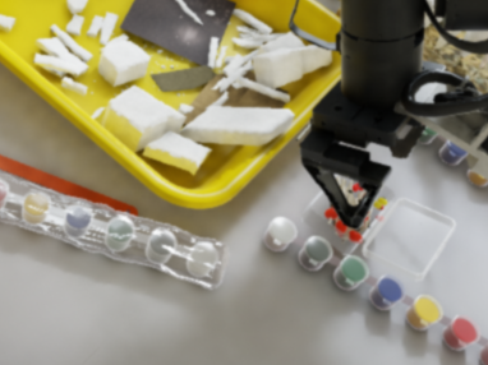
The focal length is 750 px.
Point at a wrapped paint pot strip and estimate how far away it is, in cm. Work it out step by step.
Position in the image: (120, 243)
Edge pixels: (89, 251), (104, 204)
Size in the image = √((104 - 89)² + (251 - 204)²) = 49 px
True size ≈ 3.7 cm
Distance from the camera = focal length × true size / size in the image = 750 × 3.7 / 49 = 56.6 cm
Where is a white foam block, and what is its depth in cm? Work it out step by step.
Position in the image: (147, 130)
Edge pixels: (108, 103), (202, 161)
Size in the image = √((202 - 108)² + (161 - 103)²) = 110 px
True size ≈ 9.2 cm
Distance from the camera = focal length × true size / size in the image = 750 × 9.2 / 110 = 62.7 cm
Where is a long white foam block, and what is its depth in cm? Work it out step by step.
Position in the image: (244, 119)
Edge pixels: (187, 124), (287, 128)
Size in the image = √((287 - 187)² + (128 - 124)²) = 100 px
True size ≈ 8.5 cm
Distance from the camera = focal length × true size / size in the image = 750 × 8.5 / 100 = 63.8 cm
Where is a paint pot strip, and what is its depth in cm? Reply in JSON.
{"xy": [313, 246], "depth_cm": 59.4}
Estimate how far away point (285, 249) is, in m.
0.613
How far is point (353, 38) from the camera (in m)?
0.522
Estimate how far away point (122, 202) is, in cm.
60.2
